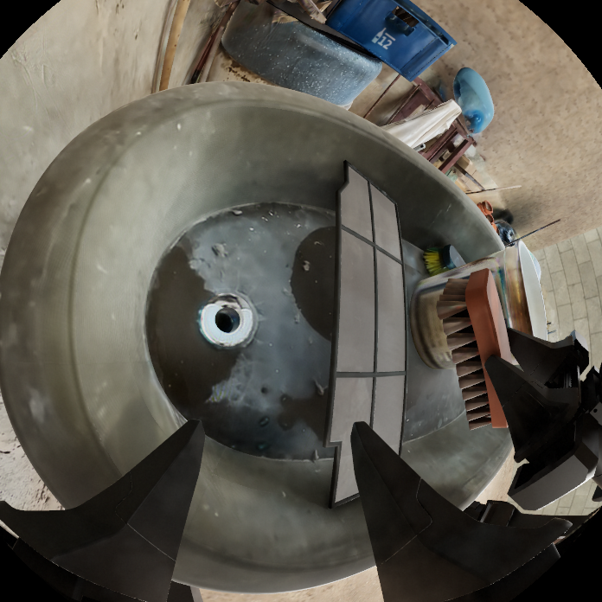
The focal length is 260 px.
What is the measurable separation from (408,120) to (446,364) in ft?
3.92

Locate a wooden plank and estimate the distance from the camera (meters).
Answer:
[309, 6], 0.235 meters

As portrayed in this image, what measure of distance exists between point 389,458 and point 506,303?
28.5cm

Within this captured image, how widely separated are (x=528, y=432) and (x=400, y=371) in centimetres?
18.1

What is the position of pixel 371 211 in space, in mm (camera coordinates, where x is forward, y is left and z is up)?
(304, -89, 112)

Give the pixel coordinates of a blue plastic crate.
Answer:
(381, 28)

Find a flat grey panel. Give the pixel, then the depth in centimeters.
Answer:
(354, 359), 24.1 centimeters

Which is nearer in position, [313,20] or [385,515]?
[385,515]

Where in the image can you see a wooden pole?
(167, 67)

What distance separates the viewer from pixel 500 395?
0.453 feet

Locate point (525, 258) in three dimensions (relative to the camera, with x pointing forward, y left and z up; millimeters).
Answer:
(299, -358, 66)

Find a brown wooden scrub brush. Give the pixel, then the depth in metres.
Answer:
(464, 305), 0.158 metres

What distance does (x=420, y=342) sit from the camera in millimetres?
366

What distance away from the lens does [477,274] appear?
0.17 m

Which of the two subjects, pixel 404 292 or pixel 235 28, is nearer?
pixel 404 292

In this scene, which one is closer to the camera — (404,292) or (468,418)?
(468,418)

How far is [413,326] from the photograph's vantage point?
374 mm

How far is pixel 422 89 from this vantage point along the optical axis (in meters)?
0.95

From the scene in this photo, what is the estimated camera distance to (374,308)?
0.27 m

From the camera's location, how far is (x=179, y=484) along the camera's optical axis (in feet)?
0.20

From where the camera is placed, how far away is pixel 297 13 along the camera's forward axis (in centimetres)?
41.4

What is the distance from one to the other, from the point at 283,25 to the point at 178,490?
0.86 m
